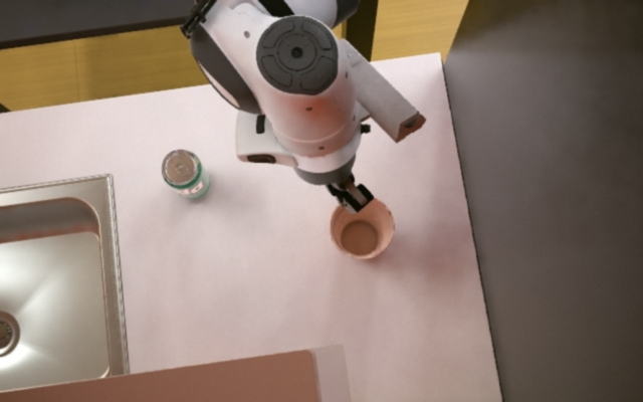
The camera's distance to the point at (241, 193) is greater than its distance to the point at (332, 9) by 411 millimeters.
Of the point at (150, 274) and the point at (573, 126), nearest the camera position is the point at (573, 126).
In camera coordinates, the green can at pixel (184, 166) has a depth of 1014 millimeters.
